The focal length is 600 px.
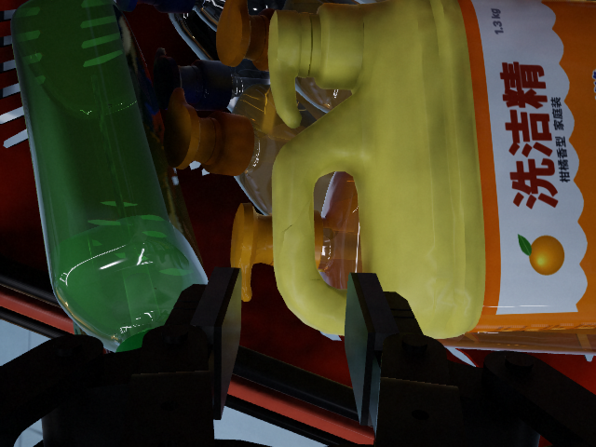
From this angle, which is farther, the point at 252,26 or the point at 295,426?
the point at 295,426

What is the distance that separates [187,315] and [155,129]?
22.0 cm

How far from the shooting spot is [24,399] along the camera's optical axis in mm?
94

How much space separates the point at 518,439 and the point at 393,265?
123 mm

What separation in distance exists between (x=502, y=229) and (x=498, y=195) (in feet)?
0.042

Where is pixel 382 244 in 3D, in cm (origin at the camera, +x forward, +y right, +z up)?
(23.4, 3.3, -0.8)

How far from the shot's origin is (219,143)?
33.2 cm

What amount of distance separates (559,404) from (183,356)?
0.064 meters

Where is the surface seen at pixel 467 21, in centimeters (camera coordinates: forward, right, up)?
(23.8, 6.7, 8.0)

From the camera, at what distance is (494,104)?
9.07 inches

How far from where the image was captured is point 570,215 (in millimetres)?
226

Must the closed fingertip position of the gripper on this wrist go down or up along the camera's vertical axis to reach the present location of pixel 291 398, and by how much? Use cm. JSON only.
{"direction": "down", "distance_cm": 8.0}

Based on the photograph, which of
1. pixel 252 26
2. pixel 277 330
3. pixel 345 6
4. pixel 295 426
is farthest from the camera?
pixel 277 330

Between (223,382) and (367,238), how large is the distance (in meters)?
0.128

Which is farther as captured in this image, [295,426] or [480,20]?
[295,426]

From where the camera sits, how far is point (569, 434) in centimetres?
9.3

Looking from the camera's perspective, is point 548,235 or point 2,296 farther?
point 2,296

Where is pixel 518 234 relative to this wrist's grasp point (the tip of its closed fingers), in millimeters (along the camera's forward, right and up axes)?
(68, 83, 19)

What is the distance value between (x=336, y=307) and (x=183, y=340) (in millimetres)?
122

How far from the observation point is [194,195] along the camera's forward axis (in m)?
0.489

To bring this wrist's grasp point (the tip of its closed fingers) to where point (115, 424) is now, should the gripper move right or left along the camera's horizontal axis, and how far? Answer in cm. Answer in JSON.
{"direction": "left", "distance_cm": 3.2}

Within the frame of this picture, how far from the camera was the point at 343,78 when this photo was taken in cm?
25.6

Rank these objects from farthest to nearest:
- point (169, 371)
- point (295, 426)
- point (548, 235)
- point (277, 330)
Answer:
point (277, 330) → point (295, 426) → point (548, 235) → point (169, 371)

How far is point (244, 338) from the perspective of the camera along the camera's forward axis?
37.4 centimetres

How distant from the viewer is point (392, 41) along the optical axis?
0.241 m

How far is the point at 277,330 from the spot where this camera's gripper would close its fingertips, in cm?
23.8

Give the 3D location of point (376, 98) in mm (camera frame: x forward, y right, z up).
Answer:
(243, 32, 51)
